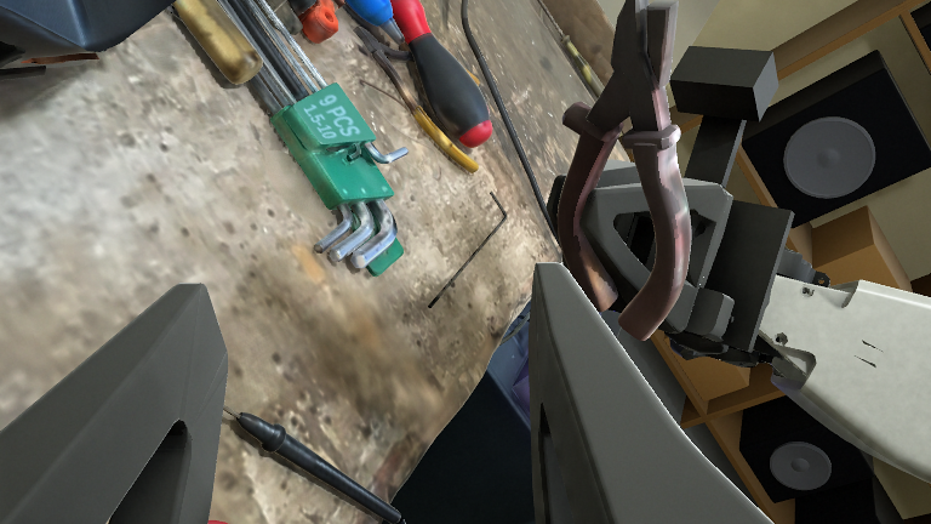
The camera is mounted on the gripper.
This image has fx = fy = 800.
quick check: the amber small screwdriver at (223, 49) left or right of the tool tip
left

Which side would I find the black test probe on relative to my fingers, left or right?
left

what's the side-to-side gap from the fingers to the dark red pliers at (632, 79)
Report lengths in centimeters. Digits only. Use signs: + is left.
-6.6

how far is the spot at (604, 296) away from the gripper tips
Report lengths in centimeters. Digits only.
24.2

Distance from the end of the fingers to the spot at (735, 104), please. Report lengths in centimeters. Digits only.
32.8

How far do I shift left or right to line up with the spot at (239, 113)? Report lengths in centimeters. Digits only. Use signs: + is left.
10.3

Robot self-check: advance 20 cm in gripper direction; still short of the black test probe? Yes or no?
no

